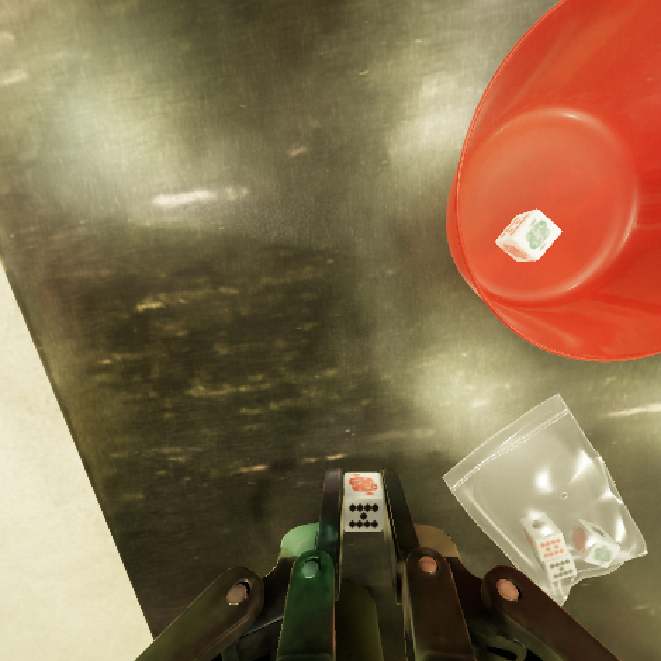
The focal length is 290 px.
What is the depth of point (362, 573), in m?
0.18
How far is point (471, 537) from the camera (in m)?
0.18
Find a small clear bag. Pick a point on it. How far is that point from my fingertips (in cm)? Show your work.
Where the fingertips would meet: pixel (362, 488), depth ≈ 12.4 cm
Small clear bag: pixel (571, 518), depth ≈ 15.7 cm
Forward = object depth - fingertip depth = 15.7 - 12.4 = 3.3 cm
Right of the fingertips ≈ 11.7 cm
Down from the fingertips ≈ 3.4 cm
Total distance = √(forward² + right² + down²) = √(3.3² + 11.7² + 3.4²) = 12.6 cm
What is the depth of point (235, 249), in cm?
14.5
